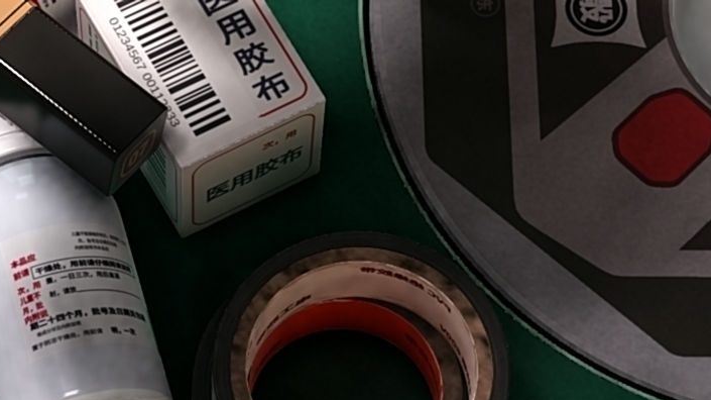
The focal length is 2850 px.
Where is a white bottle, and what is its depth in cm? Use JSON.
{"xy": [68, 248], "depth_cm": 57.0}
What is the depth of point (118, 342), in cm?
56.5
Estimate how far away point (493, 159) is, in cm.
62.2
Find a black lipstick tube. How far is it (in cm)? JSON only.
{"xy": [25, 86], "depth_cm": 56.6}
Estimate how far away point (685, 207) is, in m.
0.62
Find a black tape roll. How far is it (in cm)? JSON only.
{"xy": [415, 285], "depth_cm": 57.8}
